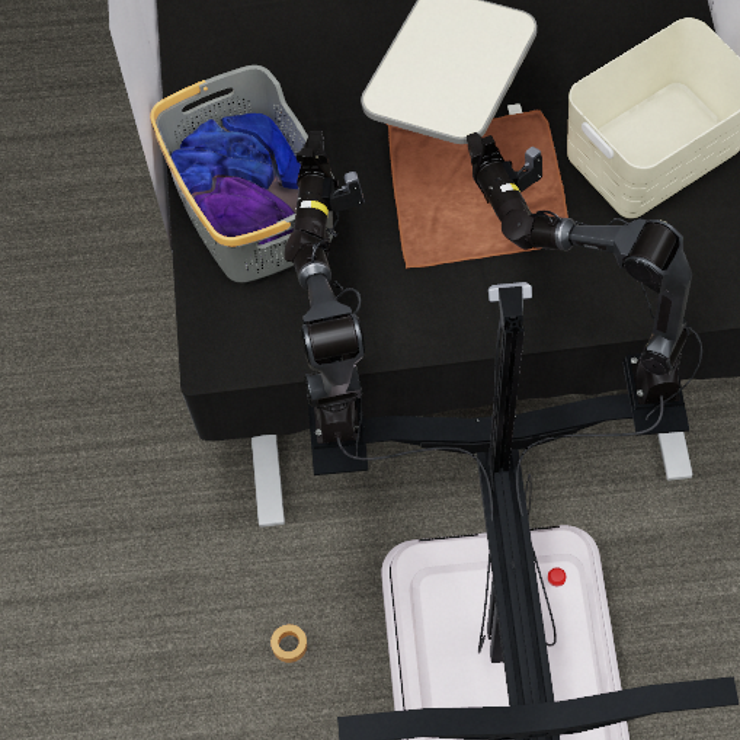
From the lens, the box lid at pixel (x=465, y=57) is about 3.1 m away.
In the real scene, the white storage box at pixel (x=682, y=111) and the box lid at pixel (x=465, y=57) are separated by 0.6 m, point to point.
Measured from the camera, the grey laundry basket at pixel (x=239, y=249) is 3.1 m away.
Looking through the camera, the spot at (x=23, y=518) is about 3.8 m away.
The distance separating the grey laundry basket at pixel (x=239, y=249) and the spot at (x=263, y=502) is roughly 0.9 m.
Between the spot at (x=554, y=58) and the spot at (x=61, y=355), the lens is nearest to the spot at (x=554, y=58).
Measured in 3D, the distance from the spot at (x=554, y=58) to the spot at (x=346, y=253) is 0.7 m.
In this image, the depth of the white storage box at pixel (x=682, y=111) is roughly 3.4 m.
